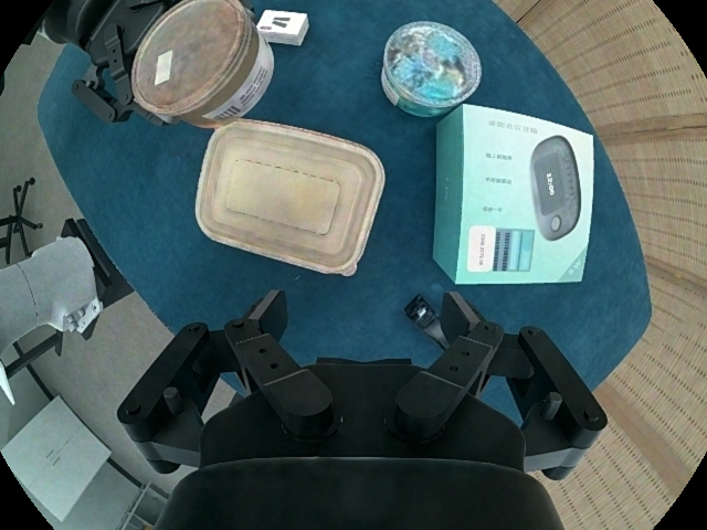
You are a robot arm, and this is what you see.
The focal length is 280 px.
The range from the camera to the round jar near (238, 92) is 13.5 centimetres.
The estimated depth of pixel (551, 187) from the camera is 20.9 centimetres.
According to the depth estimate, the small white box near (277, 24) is 22.8 centimetres from the camera.
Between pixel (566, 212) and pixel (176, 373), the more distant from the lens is pixel (566, 212).
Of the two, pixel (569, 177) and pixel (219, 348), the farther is pixel (569, 177).
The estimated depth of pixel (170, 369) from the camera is 7.1 centimetres.
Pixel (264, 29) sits 22.9 centimetres from the camera.
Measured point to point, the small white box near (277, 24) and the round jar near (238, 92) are 20.1 centimetres apart.
